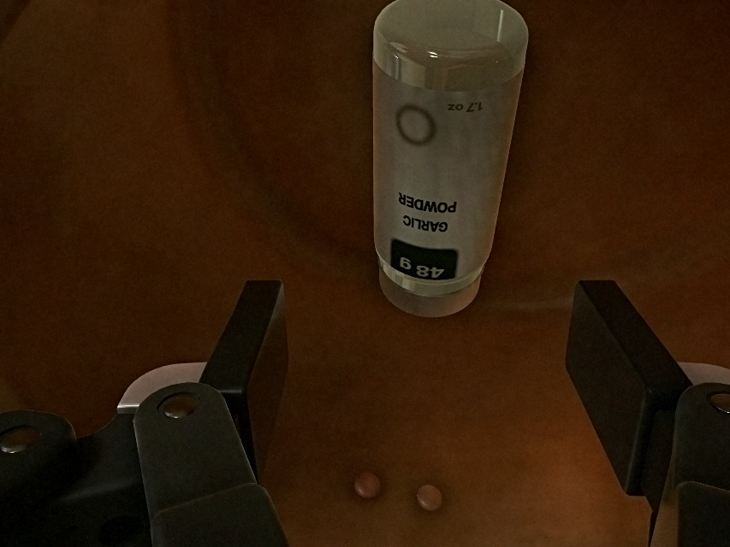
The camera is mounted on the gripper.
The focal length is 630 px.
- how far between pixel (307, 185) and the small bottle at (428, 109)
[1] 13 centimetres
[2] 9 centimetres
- 2
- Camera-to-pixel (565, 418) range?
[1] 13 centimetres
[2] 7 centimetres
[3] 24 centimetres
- 3
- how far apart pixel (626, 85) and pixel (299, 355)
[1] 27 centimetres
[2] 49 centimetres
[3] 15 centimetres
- 3
